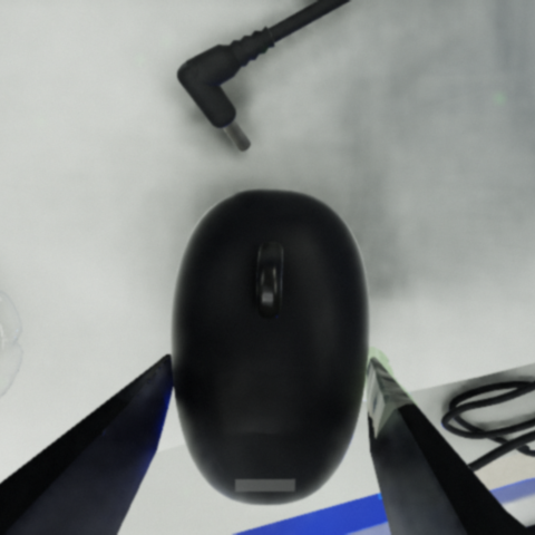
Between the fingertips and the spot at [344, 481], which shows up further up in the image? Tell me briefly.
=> The fingertips are further up in the image.
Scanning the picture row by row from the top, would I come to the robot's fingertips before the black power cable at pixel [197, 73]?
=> No.
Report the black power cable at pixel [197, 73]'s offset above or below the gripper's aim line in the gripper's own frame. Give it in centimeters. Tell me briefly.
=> Around 8.4 centimeters up, I think.
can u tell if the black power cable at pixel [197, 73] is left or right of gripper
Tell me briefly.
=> Left, I think.
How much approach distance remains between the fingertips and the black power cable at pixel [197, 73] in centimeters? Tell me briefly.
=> Estimated 2.5 centimeters.
